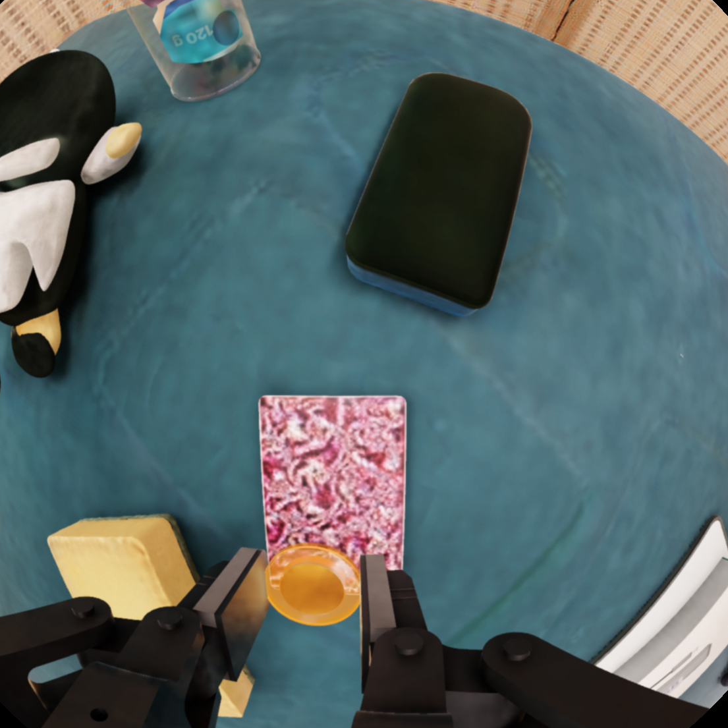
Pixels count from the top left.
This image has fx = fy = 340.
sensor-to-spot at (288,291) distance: 0.136 metres.
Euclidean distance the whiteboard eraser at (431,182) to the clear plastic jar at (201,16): 0.139 metres.
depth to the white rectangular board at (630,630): 0.121 metres.
